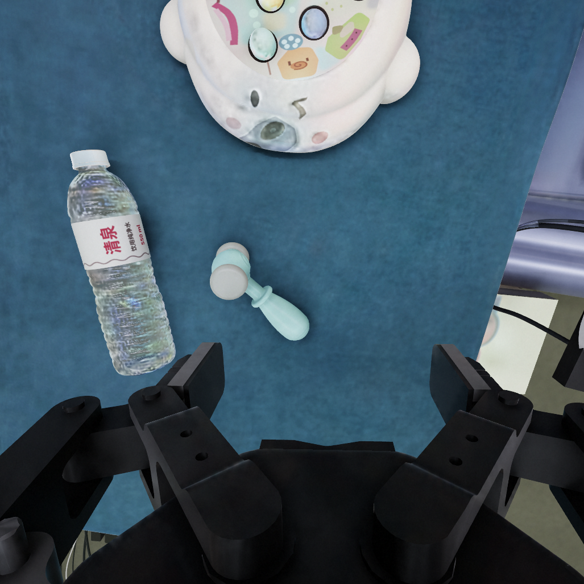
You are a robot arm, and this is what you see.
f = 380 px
the point at column 16, row 494 camera range	0.07 m.
distance camera to the clear plastic water bottle near column 117, row 244	0.36 m.
depth reading for the green hammer near column 226, row 274	0.34 m.
Distance (the clear plastic water bottle near column 117, row 244, the green hammer near column 226, row 274)	0.11 m.
the point at column 16, row 494 ↔ the point at column 143, row 41 distance	0.41 m.
distance camera to the point at column 80, row 294	0.44 m.
farther from viewpoint the point at column 54, row 450 vs the point at column 143, row 41	The point at column 143, row 41.
